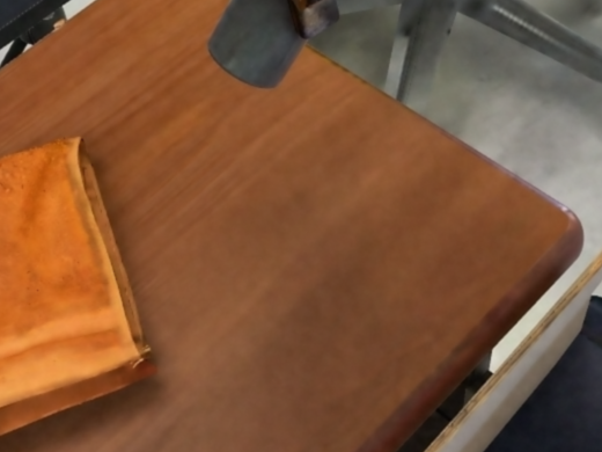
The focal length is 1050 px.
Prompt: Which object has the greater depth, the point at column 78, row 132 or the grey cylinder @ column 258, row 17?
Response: point at column 78, row 132

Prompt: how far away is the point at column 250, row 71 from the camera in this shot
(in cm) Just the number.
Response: 51.5

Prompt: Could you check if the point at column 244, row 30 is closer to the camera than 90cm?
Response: yes

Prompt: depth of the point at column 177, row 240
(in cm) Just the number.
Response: 57.7

